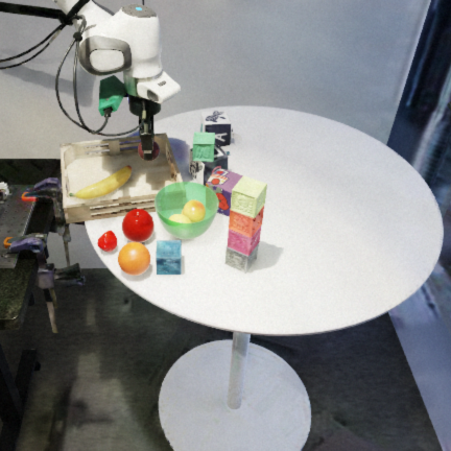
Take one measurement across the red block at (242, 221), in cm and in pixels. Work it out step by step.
Real span ~ 7.0 cm
Edges: (228, 221), (262, 221)
Apparent span = 262 - 228 = 34 px
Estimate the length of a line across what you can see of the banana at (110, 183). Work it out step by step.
Real span ~ 16.0 cm
Edges: (79, 198), (131, 173)
Apparent span = sqrt((131 - 79)**2 + (198 - 173)**2) = 58 px
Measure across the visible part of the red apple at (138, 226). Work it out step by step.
Real span ~ 7.3 cm
Edges: (122, 226), (154, 226)
Apparent span = 154 - 122 = 32 px
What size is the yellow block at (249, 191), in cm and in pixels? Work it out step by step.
Real span ~ 7.3 cm
Edges: (243, 213), (253, 179)
Apparent span = sqrt((253 - 243)**2 + (213 - 179)**2) = 35 px
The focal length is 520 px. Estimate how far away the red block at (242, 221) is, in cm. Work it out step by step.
Distance = focal length * real span / apparent span = 520 * 7.0 / 34 = 107.1 cm
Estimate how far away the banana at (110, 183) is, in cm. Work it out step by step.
Distance = focal length * real span / apparent span = 520 * 16.0 / 58 = 143.4 cm
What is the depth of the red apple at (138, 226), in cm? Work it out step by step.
Distance = focal length * real span / apparent span = 520 * 7.3 / 32 = 118.6 cm
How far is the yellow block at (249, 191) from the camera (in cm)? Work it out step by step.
Distance = focal length * real span / apparent span = 520 * 7.3 / 35 = 108.5 cm
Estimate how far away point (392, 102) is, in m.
2.032
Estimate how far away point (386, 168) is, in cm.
144.7
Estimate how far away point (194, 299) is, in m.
1.097
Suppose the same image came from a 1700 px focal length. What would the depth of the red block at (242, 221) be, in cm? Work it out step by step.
Distance = focal length * real span / apparent span = 1700 * 7.0 / 34 = 350.0 cm
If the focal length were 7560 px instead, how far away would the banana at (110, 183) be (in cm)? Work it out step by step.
Distance = focal length * real span / apparent span = 7560 * 16.0 / 58 = 2085.5 cm
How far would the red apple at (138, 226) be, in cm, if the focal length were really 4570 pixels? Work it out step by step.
Distance = focal length * real span / apparent span = 4570 * 7.3 / 32 = 1042.5 cm
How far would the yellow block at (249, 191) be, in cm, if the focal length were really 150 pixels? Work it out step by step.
Distance = focal length * real span / apparent span = 150 * 7.3 / 35 = 31.3 cm
